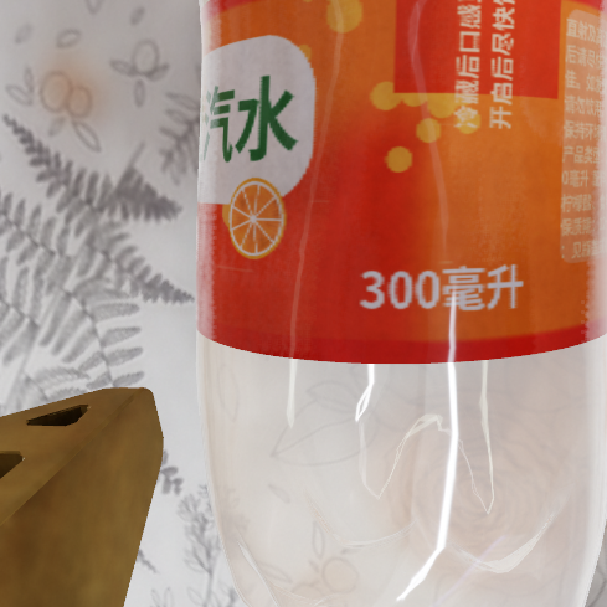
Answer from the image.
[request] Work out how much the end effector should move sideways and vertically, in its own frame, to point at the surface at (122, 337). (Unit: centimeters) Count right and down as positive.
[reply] (-6.2, 2.4)
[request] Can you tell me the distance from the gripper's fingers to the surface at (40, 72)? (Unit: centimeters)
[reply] 11.2
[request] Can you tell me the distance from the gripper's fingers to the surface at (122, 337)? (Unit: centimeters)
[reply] 8.1
